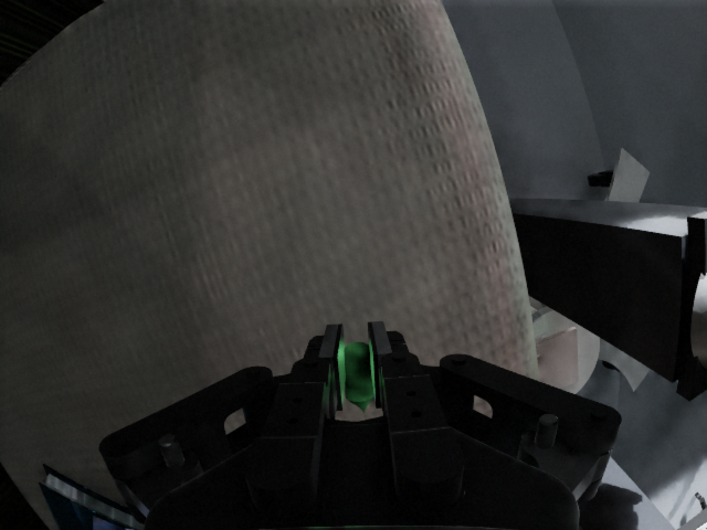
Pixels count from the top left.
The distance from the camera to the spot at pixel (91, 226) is 204 mm.
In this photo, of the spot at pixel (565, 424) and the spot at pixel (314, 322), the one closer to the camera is the spot at pixel (565, 424).
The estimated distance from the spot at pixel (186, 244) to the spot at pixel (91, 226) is 79 mm.
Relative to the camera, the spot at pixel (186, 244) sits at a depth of 208 mm.
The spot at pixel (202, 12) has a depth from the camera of 181 mm.
